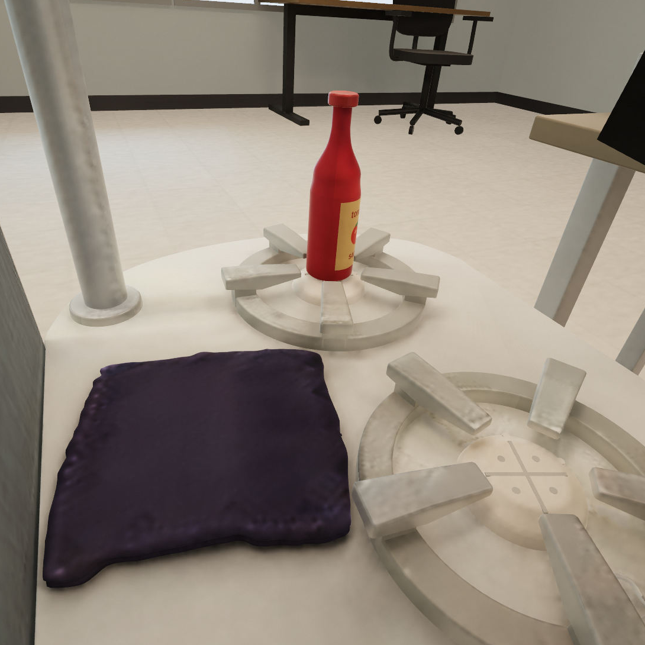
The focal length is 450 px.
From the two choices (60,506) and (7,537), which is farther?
(60,506)

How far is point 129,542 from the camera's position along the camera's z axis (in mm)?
149

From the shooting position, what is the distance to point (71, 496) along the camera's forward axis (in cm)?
16.0

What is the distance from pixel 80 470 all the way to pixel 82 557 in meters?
0.036

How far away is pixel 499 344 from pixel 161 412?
194 millimetres

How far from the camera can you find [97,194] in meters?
0.229

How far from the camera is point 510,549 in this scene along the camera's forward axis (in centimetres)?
16.2

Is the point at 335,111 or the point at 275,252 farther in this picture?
the point at 275,252

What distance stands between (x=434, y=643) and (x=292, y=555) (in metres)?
0.051

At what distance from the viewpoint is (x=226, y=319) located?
0.272 meters

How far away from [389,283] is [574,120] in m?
0.242

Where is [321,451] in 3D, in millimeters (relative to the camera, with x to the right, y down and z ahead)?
(0, 53, 185)

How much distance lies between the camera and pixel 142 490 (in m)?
0.165

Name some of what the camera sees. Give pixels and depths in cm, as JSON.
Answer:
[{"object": "red bottle", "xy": [336, 181], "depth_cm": 25.4}, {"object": "purple cloth", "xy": [130, 442], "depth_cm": 18.2}]

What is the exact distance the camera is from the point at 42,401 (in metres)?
0.214

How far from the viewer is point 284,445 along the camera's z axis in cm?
18.7

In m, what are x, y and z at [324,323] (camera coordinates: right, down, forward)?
(0.001, 0.001, 0.236)

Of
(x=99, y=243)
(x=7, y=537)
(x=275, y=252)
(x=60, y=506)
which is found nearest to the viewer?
(x=7, y=537)
